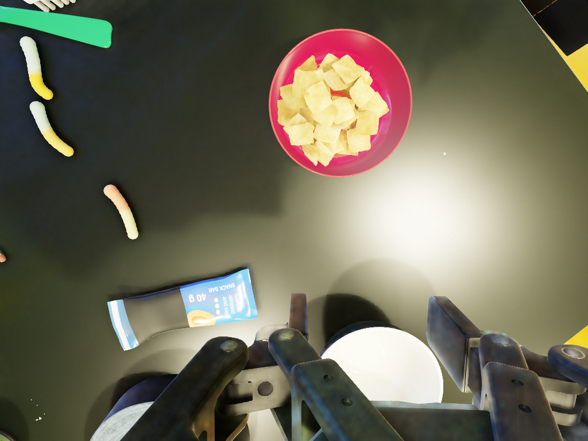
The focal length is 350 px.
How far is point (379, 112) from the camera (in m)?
0.321
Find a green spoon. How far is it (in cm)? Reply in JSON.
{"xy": [33, 19], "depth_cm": 31.3}
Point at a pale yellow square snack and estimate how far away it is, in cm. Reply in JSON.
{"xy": [326, 113], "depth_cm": 30.5}
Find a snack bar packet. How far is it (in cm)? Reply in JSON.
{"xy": [169, 314], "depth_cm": 35.0}
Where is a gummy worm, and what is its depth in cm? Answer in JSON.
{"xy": [120, 206], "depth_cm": 34.0}
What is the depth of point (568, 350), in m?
0.108
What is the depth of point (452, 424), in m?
0.083
